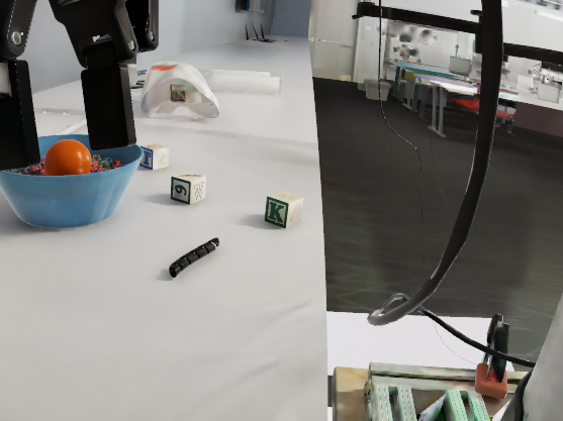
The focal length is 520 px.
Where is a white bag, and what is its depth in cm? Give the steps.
Position in the image: (178, 99)
Endpoints: (141, 90), (211, 90)
Apparent size = 211 - 141 = 70 px
Real size ~ 15.0 cm
Depth = focal length * real size / apparent size = 520 * 15.0 / 70 = 111.4 cm
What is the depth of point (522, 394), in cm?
21.7
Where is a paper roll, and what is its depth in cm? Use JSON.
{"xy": [252, 83], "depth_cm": 148.9}
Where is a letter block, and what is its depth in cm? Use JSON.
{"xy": [288, 213], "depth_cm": 54.9}
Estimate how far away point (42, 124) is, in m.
0.941
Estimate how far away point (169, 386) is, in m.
0.314
